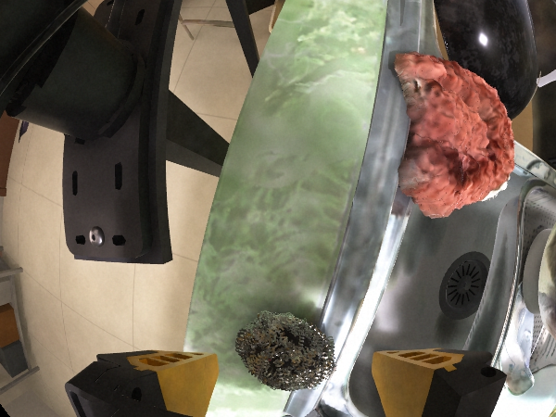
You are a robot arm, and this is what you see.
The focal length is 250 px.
Within 5 cm, is the end effector aimed at point [390, 159]? Write 1 for yes and 0 for no.
0
How far must the arm move sideways so the gripper is aligned with point [355, 31] in centimeters? Leave out the unit. Positive means right.
4.1
I'm the arm. In my wrist camera, how far is point [355, 31] above or below where I'm pointing in centimeters? Leave out the unit. Use signs: + is down.
-20.8
How far off is point [235, 383] from the hand's fingertips in centimeters? Leave out the unit.
6.4
